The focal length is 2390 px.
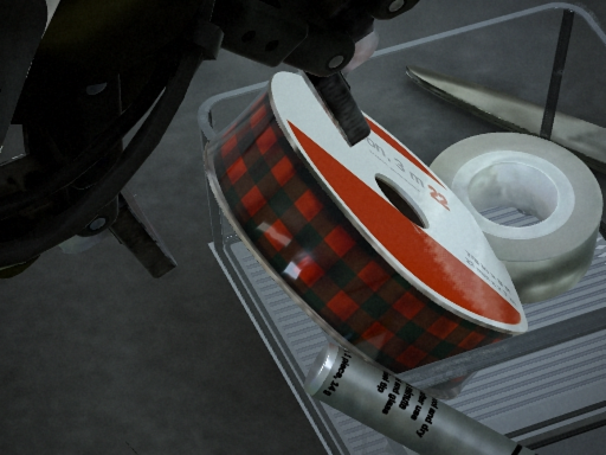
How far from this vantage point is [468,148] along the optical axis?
718mm

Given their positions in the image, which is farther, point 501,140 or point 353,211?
point 501,140

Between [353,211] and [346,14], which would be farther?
[353,211]

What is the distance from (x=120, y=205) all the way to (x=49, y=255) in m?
0.164

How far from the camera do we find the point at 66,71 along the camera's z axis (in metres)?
0.455

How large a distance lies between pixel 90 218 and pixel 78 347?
0.233 meters

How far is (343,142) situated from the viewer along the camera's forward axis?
65.5cm

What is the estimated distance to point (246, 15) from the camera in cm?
50.2

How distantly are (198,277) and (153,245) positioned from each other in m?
0.140

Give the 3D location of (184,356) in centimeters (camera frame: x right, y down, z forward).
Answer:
(-3.4, 3.7, 68.8)

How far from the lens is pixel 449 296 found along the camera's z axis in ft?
2.037

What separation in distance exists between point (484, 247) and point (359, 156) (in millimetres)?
54

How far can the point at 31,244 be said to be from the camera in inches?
17.97

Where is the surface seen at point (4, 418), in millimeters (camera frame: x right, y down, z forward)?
(-84, 54, 670)

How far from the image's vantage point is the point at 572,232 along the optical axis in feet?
2.284

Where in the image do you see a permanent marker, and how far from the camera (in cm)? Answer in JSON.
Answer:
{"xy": [433, 430], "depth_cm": 58.9}

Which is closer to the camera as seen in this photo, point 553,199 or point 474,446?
point 474,446

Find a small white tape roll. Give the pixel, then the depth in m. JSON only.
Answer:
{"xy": [567, 180], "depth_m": 0.711}

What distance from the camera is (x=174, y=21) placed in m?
0.455
